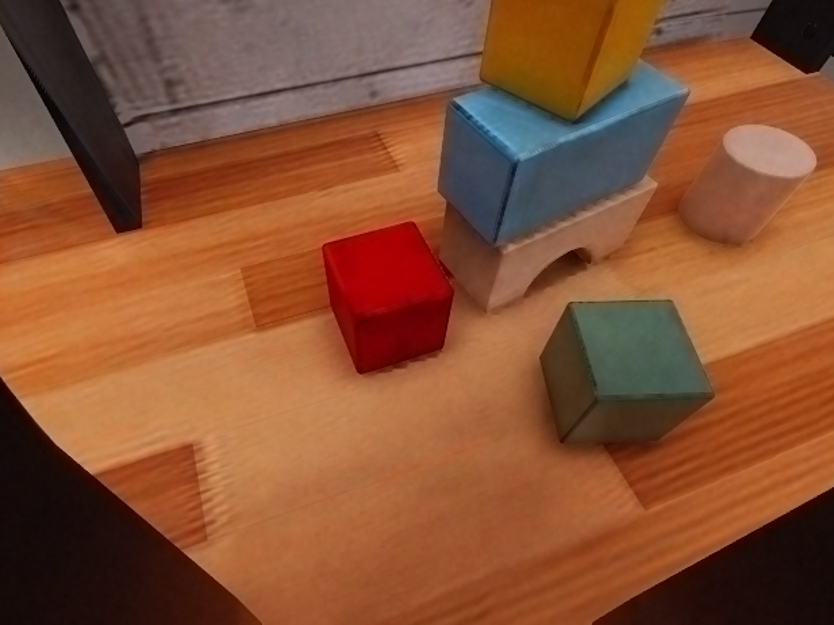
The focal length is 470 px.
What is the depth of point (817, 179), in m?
0.20
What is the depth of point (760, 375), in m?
0.15
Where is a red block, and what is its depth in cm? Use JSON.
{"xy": [404, 306], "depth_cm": 12.5}
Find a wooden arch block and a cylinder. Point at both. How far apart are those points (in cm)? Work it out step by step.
Wooden arch block: pixel (592, 234), depth ≈ 15.3 cm
Cylinder: pixel (757, 175), depth ≈ 15.3 cm
Offset across the image ≈ 5.7 cm
Depth offset = 15.3 - 15.3 = 0.0 cm
Total distance = √(offset across the image² + depth offset²) = √(5.7² + 0.0²) = 5.7 cm
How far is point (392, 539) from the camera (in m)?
0.12
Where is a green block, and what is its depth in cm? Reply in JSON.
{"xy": [595, 379], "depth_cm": 11.3}
